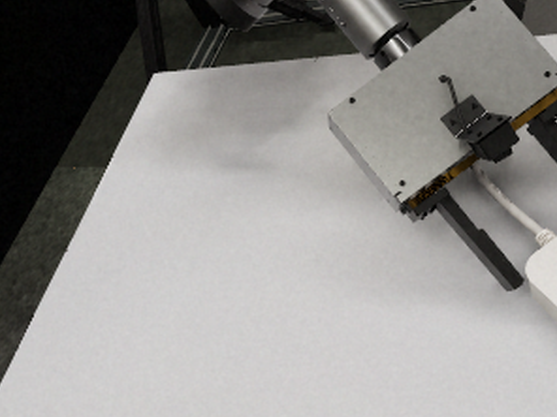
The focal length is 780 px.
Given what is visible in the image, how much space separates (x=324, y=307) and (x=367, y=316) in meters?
0.039

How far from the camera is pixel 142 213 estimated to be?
794 millimetres

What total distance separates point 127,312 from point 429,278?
0.285 m

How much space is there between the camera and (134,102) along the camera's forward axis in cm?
206.5

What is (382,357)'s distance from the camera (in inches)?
22.97

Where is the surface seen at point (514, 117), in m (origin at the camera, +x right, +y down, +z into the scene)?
(0.160, -0.061, 0.547)

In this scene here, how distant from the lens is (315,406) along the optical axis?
1.909 feet

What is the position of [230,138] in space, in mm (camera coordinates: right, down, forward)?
(-50, -72, 804)

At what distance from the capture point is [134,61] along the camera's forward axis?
2182 millimetres

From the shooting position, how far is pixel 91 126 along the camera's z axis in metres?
2.086

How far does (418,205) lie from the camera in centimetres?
54.6

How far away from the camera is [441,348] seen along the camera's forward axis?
569 mm

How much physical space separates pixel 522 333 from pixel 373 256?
13.8 centimetres

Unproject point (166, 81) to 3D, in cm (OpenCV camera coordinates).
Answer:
(-13.1, -14.7, 91.1)

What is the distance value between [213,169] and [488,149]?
1.102 ft

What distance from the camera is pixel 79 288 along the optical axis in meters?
0.767
